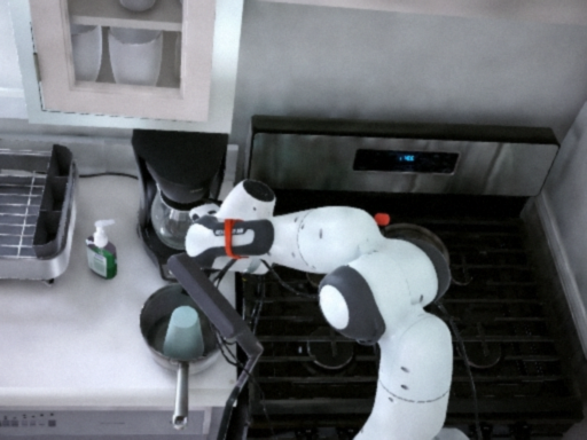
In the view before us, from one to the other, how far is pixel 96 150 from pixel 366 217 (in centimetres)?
97.3

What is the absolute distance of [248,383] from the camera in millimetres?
1738

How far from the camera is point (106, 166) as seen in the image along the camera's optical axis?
2.04 meters

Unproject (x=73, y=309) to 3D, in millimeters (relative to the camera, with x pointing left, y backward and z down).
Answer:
(491, -1784, 201)

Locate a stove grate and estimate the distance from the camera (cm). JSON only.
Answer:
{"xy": [299, 405], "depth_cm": 168.1}

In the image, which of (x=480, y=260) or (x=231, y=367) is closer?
(x=231, y=367)

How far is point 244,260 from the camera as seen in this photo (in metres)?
1.49

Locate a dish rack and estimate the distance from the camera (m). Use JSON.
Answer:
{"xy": [39, 270], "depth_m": 1.738}

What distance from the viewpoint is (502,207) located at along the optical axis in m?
2.09

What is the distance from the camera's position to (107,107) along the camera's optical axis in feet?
4.78

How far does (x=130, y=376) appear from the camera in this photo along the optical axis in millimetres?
1704

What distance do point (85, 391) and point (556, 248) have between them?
1226mm

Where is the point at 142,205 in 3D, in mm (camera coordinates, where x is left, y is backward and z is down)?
(347, -1832, -33)

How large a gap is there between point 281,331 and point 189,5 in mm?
830

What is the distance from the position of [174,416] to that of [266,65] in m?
0.81

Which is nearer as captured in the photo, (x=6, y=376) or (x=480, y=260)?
(x=6, y=376)

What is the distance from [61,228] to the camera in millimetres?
1774

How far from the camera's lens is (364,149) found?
188.3 centimetres

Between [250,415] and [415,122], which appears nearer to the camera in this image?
[250,415]
